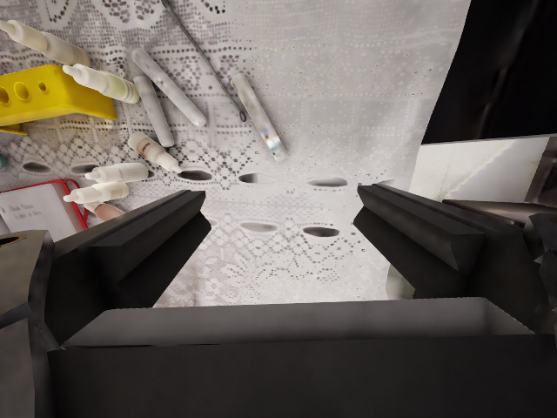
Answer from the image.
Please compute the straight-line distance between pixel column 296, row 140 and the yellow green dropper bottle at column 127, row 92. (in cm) around 20.1 cm
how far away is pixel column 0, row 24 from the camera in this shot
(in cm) around 16.1 cm
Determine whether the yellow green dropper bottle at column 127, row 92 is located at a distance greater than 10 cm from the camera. yes
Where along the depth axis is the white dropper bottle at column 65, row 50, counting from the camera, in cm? around 19.8 cm
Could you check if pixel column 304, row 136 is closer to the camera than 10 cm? no
